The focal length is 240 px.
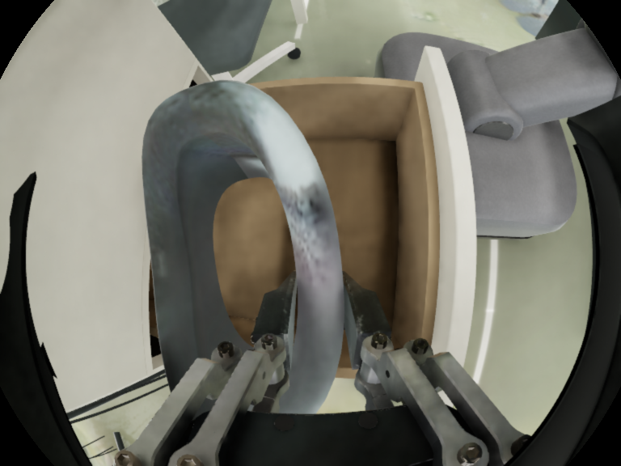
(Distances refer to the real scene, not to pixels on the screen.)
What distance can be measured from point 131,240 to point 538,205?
67.4 centimetres

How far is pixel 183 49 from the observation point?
6.44 inches

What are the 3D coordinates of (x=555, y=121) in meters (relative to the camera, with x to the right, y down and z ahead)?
(0.683, -0.309, 0.355)

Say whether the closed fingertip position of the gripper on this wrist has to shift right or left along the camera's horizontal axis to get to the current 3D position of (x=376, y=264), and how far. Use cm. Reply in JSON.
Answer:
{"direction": "right", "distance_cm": 7.3}

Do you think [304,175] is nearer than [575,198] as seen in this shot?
Yes

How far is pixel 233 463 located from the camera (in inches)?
1.18

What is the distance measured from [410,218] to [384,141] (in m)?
0.127

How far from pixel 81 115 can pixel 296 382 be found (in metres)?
0.194

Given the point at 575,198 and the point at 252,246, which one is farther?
the point at 575,198

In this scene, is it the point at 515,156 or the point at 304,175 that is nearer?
the point at 304,175

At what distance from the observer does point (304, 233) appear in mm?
114

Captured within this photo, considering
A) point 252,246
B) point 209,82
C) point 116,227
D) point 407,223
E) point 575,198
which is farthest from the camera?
point 575,198

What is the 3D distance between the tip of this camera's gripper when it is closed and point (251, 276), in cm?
17.8

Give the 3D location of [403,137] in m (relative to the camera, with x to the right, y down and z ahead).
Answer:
(0.107, -0.109, 0.246)

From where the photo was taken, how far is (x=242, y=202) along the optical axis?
0.308 m

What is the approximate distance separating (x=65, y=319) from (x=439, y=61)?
34.1 centimetres

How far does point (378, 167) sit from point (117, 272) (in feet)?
0.970

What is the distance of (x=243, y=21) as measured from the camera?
30.1 centimetres

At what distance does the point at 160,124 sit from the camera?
0.092m

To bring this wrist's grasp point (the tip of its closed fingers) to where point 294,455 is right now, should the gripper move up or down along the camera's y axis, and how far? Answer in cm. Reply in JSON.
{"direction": "down", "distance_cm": 2.1}

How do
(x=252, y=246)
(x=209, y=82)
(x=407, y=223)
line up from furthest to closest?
(x=252, y=246) > (x=407, y=223) > (x=209, y=82)

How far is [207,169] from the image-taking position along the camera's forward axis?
148 millimetres

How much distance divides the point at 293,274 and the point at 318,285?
0.021 meters

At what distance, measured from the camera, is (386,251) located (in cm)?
27.3

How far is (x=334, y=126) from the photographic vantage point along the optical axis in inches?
10.70

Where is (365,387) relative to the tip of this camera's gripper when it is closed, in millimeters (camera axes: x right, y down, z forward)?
(15, 29, -67)

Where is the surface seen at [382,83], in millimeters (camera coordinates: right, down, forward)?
(68, -140, 186)
